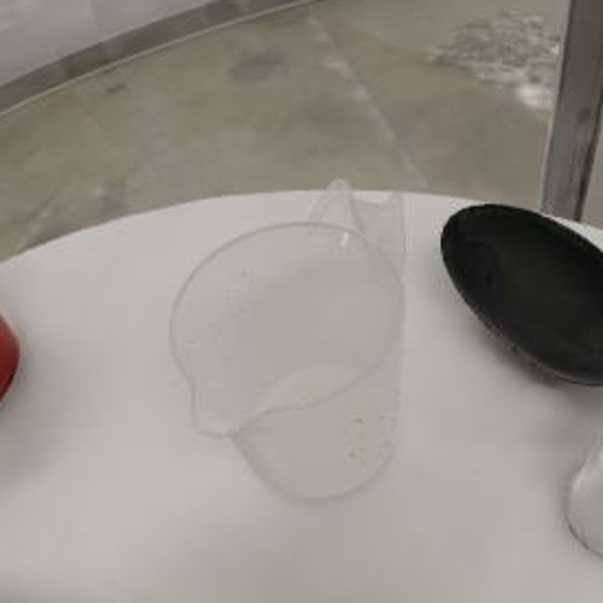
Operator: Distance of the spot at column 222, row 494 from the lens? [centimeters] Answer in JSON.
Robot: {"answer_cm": 28.6}
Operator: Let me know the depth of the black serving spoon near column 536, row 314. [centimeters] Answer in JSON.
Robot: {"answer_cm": 31.3}
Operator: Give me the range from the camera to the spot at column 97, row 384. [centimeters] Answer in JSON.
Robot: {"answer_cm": 33.7}
